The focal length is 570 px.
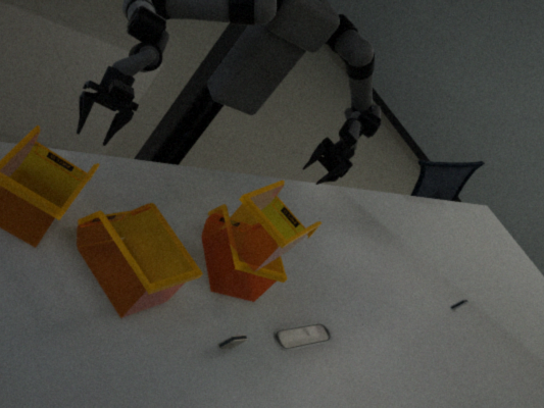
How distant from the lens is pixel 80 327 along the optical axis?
43.55 inches

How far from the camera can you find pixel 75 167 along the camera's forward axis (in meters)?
1.30

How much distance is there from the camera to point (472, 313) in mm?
2237

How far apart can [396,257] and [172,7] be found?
1.24 m

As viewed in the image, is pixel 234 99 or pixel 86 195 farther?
pixel 234 99

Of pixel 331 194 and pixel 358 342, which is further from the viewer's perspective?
pixel 331 194

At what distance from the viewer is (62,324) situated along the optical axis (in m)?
1.09

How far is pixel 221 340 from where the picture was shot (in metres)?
1.31

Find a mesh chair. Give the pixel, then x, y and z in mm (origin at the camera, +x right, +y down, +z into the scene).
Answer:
(440, 179), at (916, -136, 3087)

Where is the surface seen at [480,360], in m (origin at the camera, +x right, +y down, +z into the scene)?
(0.741, 0.558, 2.016)

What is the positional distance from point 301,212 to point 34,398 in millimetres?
1129

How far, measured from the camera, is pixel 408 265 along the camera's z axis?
217.4 centimetres

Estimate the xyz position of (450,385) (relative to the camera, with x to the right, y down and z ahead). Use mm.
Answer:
(562, 570, 1785)

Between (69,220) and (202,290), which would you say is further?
(202,290)

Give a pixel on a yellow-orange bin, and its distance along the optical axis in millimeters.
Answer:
(245, 231), 1318 millimeters

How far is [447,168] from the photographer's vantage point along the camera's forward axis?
3080 mm

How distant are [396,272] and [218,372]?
101.2 centimetres

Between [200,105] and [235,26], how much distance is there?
27.3cm

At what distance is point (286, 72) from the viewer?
67.22 inches
